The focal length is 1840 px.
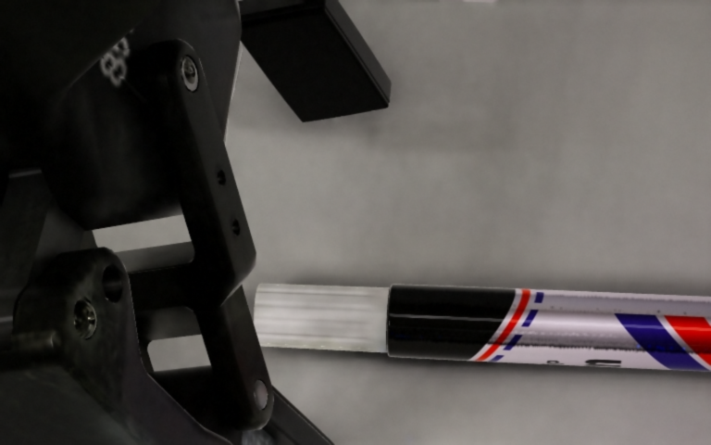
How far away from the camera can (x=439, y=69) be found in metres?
0.42

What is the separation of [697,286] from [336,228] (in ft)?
0.26

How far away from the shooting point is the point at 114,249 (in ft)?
1.32

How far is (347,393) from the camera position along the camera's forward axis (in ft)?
1.25

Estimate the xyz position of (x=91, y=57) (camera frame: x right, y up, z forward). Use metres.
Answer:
(-0.038, 0.024, 0.265)

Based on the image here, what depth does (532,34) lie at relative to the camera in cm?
42.6

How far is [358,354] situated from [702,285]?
0.07 meters

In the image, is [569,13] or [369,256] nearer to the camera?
[369,256]

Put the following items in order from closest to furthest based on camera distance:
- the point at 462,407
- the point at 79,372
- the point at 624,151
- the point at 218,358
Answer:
the point at 79,372 → the point at 218,358 → the point at 462,407 → the point at 624,151

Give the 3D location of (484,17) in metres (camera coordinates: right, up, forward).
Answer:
(0.030, 0.048, 0.430)

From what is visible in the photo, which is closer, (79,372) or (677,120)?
(79,372)

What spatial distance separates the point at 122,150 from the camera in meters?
0.29

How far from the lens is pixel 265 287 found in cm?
37.9

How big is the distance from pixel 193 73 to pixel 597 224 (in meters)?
0.13

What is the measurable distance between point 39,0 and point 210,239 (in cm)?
6.1

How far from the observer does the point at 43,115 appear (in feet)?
0.89

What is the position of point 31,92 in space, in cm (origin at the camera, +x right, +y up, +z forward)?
(-4.7, 1.9, 26.6)

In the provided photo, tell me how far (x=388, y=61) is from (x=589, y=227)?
0.06 meters

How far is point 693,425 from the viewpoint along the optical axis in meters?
0.37

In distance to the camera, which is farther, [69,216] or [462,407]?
[462,407]

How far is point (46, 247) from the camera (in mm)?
276

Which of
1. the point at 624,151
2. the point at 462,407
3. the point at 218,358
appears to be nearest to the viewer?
the point at 218,358

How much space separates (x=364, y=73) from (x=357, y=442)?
76 millimetres
